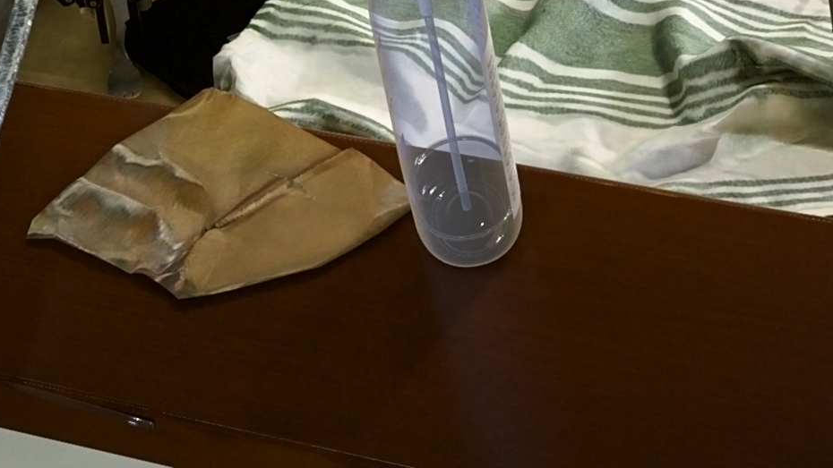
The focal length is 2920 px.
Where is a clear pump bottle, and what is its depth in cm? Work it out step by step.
Position in the image: (431, 51)
Edges: (388, 112), (500, 88)
Size in pixels = √((500 - 388)² + (112 - 88)²) = 115 px
Physical size ≈ 6.6 cm
Distance from the camera = focal length · physical size / size in pixels = 2920 · 6.6 / 115 = 167.6 cm
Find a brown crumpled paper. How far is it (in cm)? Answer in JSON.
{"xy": [214, 192], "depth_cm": 183.5}
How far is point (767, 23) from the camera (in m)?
2.141
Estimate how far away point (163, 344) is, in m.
1.730
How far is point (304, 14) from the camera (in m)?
2.206
